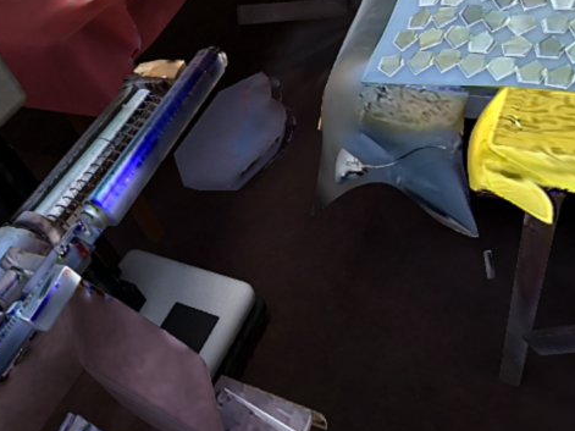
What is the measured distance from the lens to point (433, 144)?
94.7 centimetres

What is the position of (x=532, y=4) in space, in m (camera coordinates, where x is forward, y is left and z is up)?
(0.962, -0.419, 0.362)

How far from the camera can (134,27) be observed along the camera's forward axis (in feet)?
4.069

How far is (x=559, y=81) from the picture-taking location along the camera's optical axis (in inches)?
32.63

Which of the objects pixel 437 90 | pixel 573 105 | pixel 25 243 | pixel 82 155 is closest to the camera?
pixel 25 243

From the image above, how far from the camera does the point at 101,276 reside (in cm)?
138.3

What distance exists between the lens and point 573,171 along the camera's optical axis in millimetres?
771

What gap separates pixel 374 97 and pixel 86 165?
51.1cm

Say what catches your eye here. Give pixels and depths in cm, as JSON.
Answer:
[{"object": "grey sheet", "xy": [359, 128], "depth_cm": 100.9}, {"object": "tan block", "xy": [166, 68], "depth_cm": 76.3}, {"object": "yellow block", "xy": [519, 162], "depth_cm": 79.8}, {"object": "long cylinder", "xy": [108, 210], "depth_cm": 51.7}, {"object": "greyish-purple slab", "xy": [220, 133], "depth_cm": 200.9}, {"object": "light blue tiled board", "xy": [404, 77], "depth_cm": 92.8}]

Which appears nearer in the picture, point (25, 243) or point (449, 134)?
point (25, 243)

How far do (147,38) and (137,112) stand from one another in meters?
0.719

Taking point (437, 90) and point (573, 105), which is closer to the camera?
point (573, 105)

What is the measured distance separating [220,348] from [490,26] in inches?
38.32

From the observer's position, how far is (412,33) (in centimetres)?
98.9

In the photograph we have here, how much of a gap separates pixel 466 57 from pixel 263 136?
115.8 centimetres

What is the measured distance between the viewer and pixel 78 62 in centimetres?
116.4

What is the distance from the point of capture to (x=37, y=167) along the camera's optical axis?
1440mm

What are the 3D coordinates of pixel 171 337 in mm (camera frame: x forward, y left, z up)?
(524, 113, -119)
